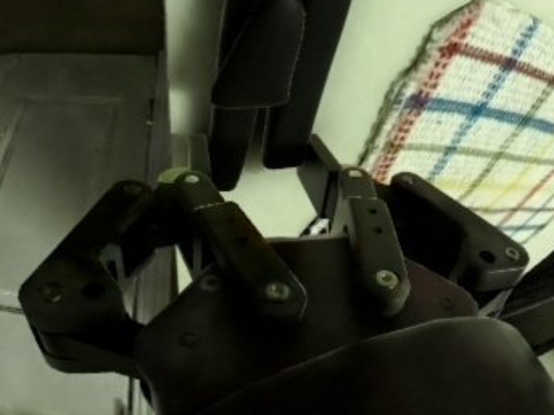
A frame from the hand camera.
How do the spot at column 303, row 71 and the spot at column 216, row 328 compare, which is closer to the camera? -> spot at column 216, row 328
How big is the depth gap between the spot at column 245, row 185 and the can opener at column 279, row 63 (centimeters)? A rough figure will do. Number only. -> 9
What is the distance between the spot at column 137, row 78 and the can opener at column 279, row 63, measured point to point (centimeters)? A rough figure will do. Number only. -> 102
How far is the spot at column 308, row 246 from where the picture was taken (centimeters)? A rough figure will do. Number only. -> 10
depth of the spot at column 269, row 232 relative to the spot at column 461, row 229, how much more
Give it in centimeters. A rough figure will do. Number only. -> 13
